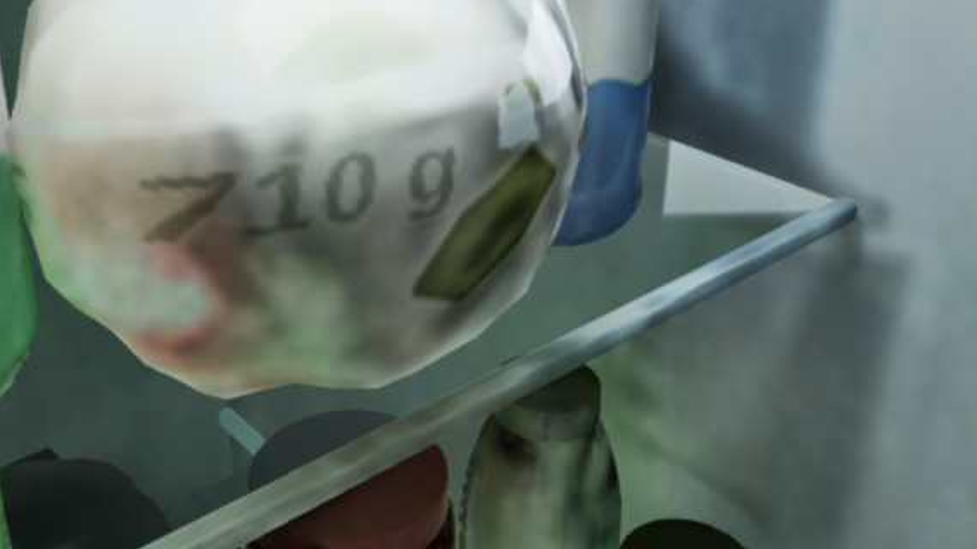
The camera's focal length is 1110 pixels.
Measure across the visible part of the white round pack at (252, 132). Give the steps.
True span ≈ 12.3 cm
Endpoints: (7, 150), (588, 109)
Span in the image = √((588 − 7)² + (150 − 109)²) = 582 px
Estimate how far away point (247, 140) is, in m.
0.200
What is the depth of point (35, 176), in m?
0.233
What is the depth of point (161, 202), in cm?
20.7
